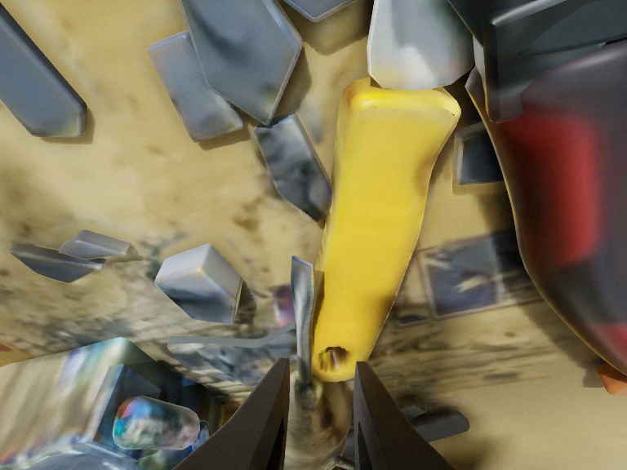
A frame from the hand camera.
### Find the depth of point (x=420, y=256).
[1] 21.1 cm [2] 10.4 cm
2

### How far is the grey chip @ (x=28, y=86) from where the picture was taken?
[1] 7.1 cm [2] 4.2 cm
1

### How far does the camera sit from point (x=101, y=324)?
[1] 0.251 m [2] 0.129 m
2

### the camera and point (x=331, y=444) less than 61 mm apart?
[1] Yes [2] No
2

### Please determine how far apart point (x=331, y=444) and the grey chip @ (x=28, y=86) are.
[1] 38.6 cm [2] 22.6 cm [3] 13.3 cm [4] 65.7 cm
3

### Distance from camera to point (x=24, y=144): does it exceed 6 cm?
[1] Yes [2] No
1

